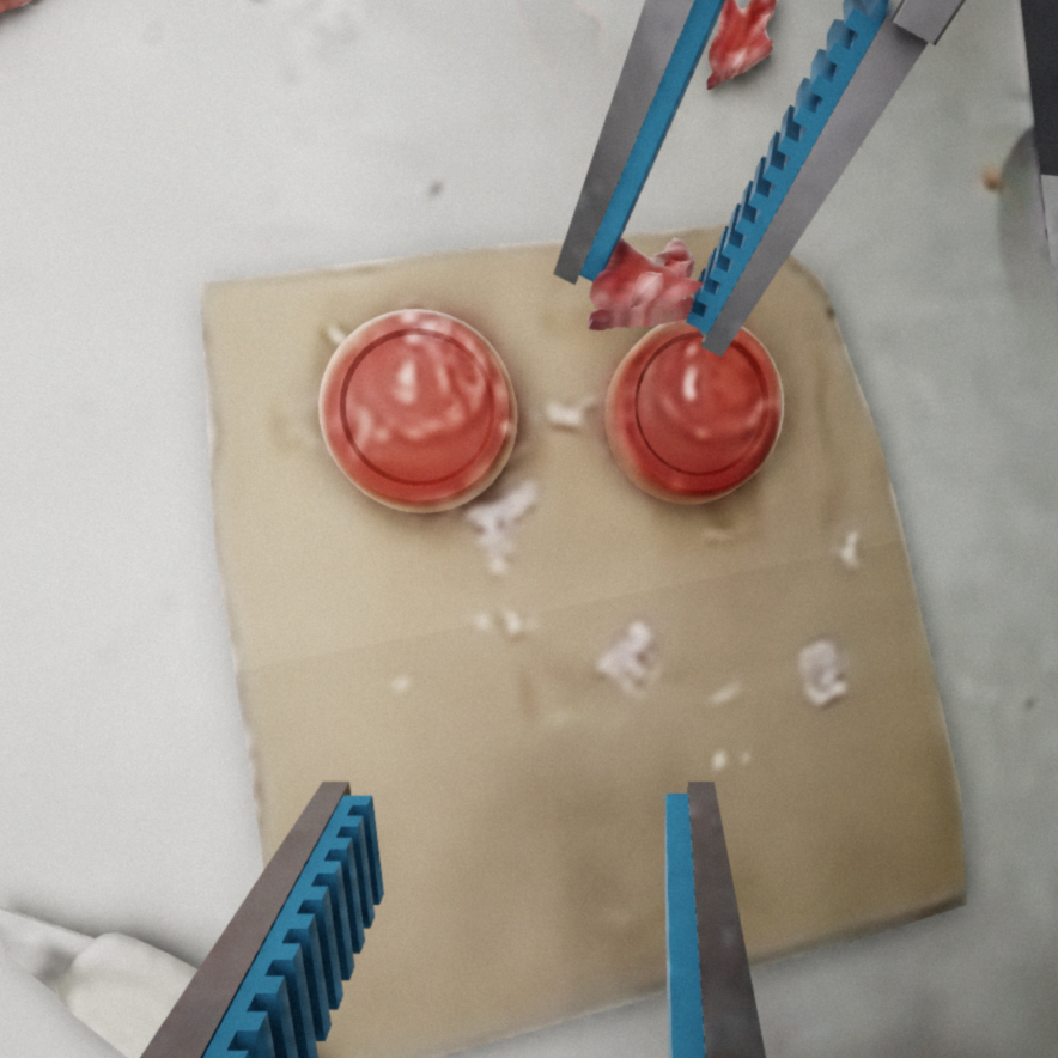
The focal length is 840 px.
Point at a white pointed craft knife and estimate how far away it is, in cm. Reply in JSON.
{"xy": [141, 998], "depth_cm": 15.4}
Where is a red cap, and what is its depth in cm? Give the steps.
Pixel: (389, 403)
Edge pixels: (385, 313), (450, 508)
Span in the image = sqrt((450 - 385)^2 + (508 - 313)^2) = 206 px
Actual span: about 4.2 cm
Distance = focal length * actual span / span in the image = 840 * 4.2 / 206 = 17.1 cm
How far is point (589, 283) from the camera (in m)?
0.199
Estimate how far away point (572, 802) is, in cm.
18.0
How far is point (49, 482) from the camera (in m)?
0.171
